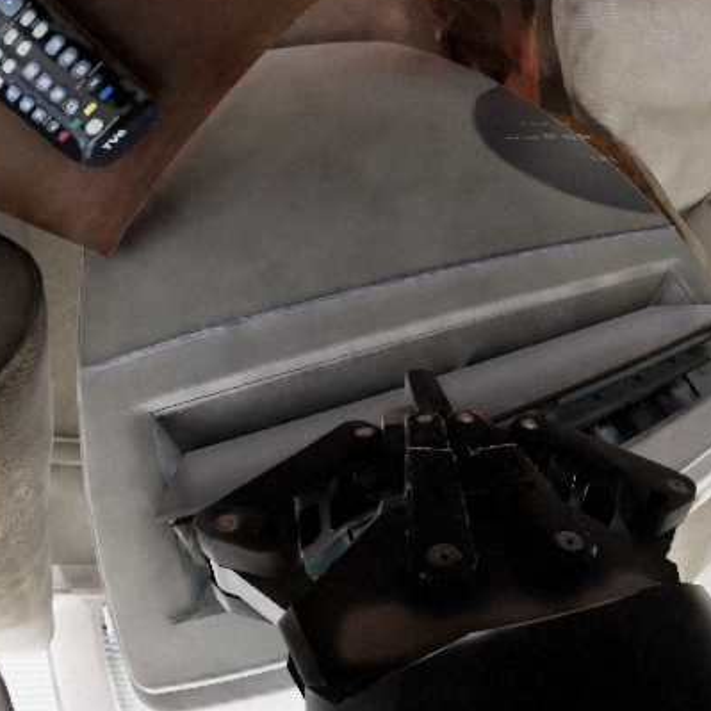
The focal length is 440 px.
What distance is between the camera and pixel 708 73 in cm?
36.0

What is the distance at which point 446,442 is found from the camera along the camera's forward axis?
0.374 ft

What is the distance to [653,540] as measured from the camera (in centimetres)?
8.4

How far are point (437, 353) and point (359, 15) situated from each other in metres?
0.719

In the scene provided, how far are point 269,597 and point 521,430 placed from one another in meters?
0.081

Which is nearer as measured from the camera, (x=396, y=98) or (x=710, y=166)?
(x=396, y=98)

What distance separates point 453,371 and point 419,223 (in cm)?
9.3

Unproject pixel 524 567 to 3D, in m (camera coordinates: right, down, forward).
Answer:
(0.033, 0.041, 0.074)

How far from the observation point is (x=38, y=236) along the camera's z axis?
2.318ft

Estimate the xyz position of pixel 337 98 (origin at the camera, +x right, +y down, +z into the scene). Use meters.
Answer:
(-0.016, -0.245, 0.375)

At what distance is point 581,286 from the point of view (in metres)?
0.250

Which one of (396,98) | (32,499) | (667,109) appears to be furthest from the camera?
(667,109)

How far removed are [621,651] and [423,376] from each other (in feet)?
0.429

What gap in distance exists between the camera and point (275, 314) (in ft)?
0.728

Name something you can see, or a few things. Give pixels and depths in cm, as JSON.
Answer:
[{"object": "black remote", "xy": [11, 49], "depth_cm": 10.8}]

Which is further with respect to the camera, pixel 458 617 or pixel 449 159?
pixel 449 159

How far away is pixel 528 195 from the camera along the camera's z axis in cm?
29.0

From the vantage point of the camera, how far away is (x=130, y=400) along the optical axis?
194mm
